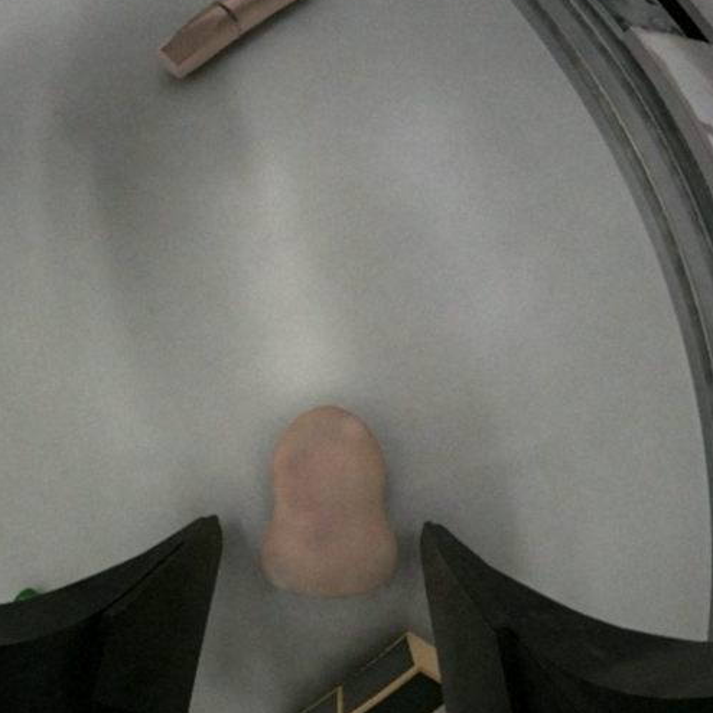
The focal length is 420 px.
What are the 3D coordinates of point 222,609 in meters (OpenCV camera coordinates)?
(-0.048, 0.093, 0.128)

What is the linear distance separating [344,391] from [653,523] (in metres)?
0.144

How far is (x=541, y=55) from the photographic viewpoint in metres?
0.152

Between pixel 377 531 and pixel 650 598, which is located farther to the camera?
pixel 650 598

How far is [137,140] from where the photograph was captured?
13.9cm

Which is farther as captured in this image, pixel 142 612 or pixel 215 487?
pixel 215 487

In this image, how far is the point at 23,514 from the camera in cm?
12.6

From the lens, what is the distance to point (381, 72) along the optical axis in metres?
0.146

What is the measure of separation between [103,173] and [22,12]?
0.636 feet

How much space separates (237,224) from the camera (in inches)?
5.46

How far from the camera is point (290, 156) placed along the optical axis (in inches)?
5.57

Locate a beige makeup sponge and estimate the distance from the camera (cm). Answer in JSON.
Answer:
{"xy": [328, 524], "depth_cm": 10.1}

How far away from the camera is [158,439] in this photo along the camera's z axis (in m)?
0.132

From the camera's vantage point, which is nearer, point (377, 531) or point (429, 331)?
point (377, 531)

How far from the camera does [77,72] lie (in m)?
0.141

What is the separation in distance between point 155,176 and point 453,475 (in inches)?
6.16

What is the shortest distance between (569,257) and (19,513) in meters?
0.246

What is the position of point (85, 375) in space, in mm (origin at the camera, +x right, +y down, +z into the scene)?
(-100, 8, 132)

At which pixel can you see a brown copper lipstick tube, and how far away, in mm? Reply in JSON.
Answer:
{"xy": [182, 46], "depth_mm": 126}
